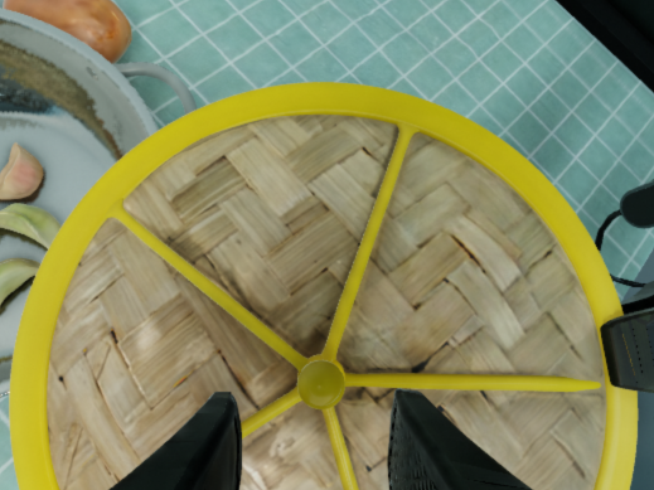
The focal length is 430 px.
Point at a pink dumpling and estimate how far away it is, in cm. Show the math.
Location: (8, 187)
Opposite edges: (8, 198), (31, 154)
Size in the image = √((31 - 8)² + (198 - 154)²) = 50 px
Actual size ≈ 3.9 cm
Distance = focal length × actual size / size in the image = 430 × 3.9 / 50 = 33.5 cm
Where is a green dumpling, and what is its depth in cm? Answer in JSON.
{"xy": [19, 214], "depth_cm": 30.5}
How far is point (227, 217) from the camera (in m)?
0.15
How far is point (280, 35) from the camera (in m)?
0.44
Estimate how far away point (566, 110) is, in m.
0.50
